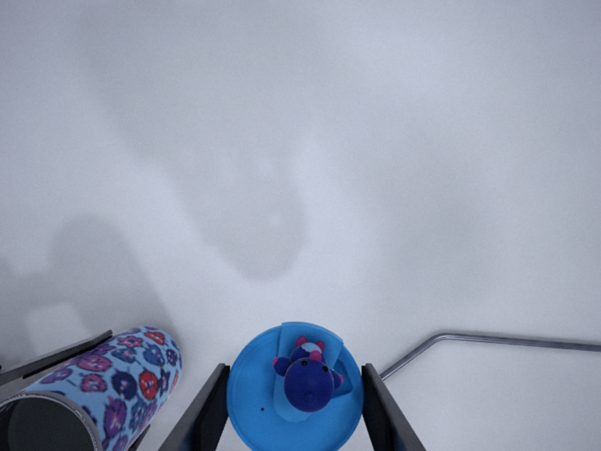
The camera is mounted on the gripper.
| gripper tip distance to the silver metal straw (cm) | 16.7 |
